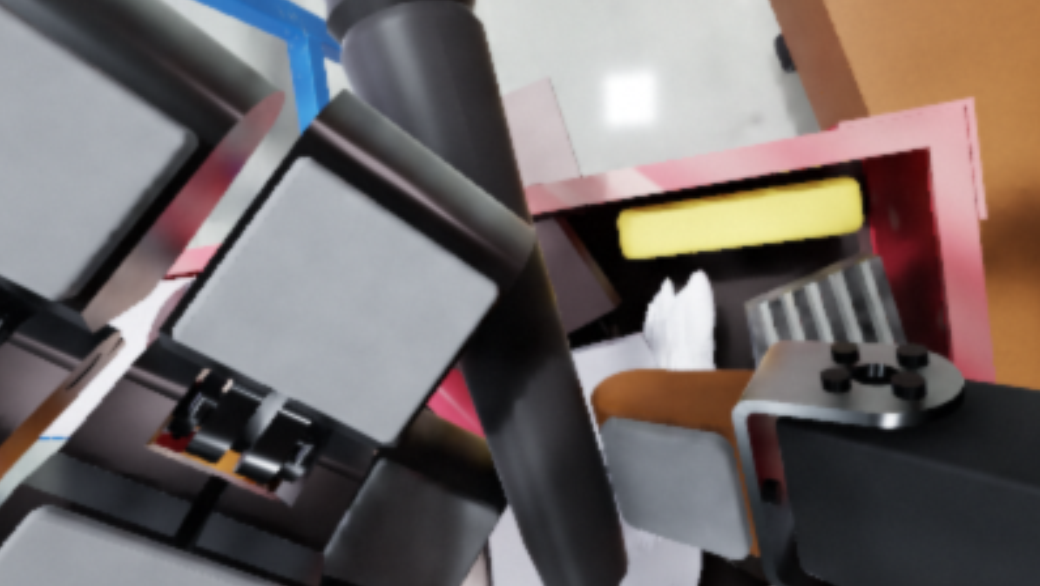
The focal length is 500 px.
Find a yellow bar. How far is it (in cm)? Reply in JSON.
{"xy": [769, 226], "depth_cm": 15.4}
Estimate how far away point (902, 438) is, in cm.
6.4
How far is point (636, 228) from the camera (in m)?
0.165
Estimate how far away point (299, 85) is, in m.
0.736
